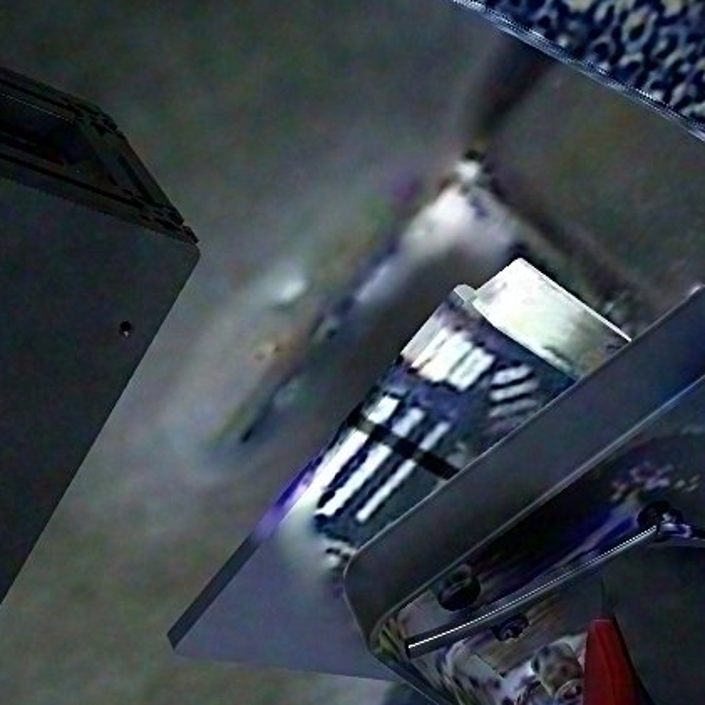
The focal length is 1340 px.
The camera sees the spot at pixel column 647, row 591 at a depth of 18.9cm.
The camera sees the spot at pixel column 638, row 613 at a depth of 18.3cm.
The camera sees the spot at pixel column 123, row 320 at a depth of 74.7cm.
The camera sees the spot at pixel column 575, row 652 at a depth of 26.9cm.
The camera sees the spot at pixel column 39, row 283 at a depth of 70.9cm.
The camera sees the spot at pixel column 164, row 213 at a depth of 76.0cm.
